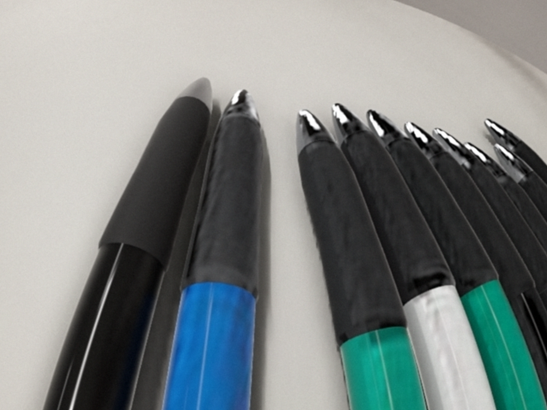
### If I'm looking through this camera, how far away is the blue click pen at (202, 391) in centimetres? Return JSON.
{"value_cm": 3}

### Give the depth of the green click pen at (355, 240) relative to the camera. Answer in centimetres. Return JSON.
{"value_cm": 5}

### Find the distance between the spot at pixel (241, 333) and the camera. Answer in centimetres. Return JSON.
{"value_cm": 4}

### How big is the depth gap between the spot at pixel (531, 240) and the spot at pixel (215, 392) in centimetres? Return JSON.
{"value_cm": 3}

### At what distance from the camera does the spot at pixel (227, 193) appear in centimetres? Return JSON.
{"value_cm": 5}

